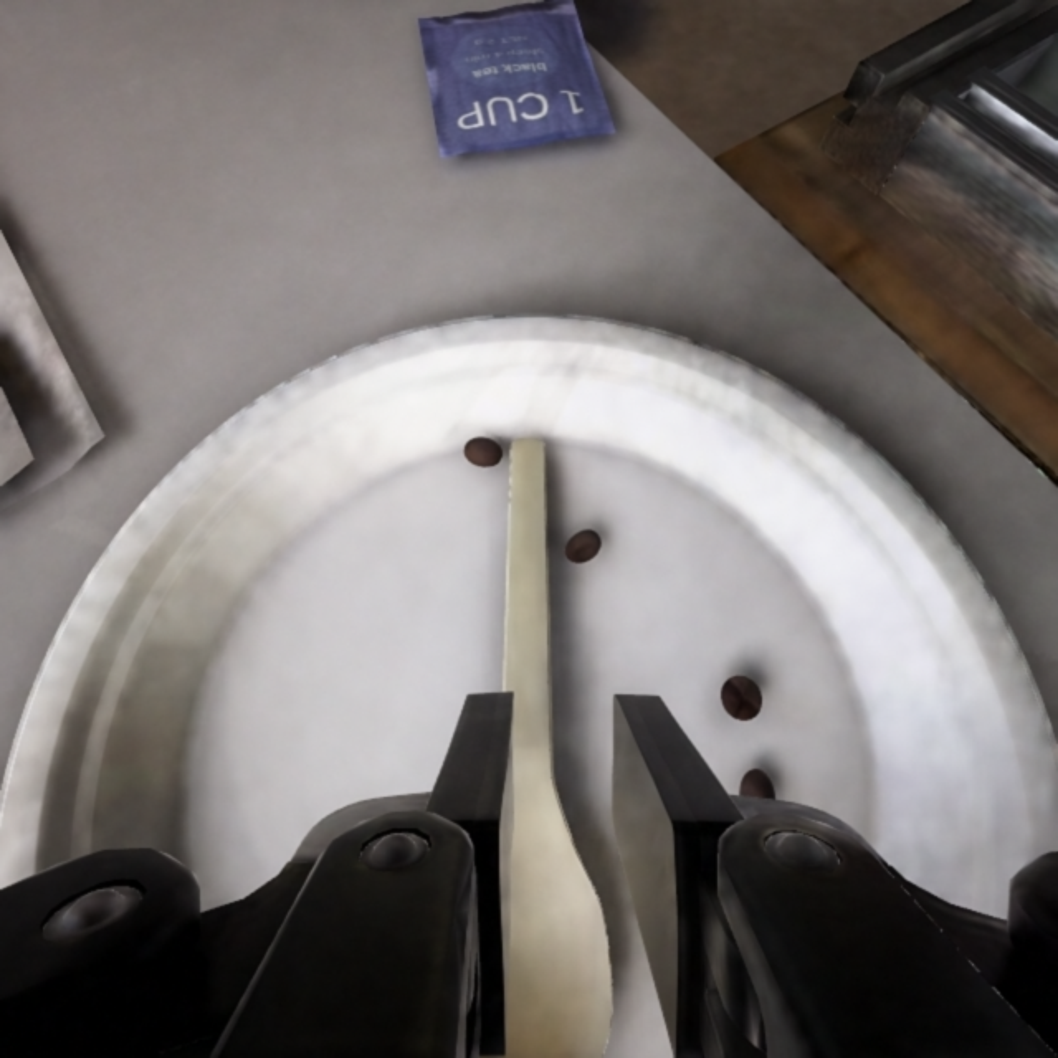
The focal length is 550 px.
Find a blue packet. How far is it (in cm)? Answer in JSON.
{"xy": [481, 93], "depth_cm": 20.3}
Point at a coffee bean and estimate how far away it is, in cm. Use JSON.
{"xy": [749, 705], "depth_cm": 13.0}
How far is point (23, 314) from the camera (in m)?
0.17
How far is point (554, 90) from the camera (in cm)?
20.4
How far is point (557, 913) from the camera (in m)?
0.12
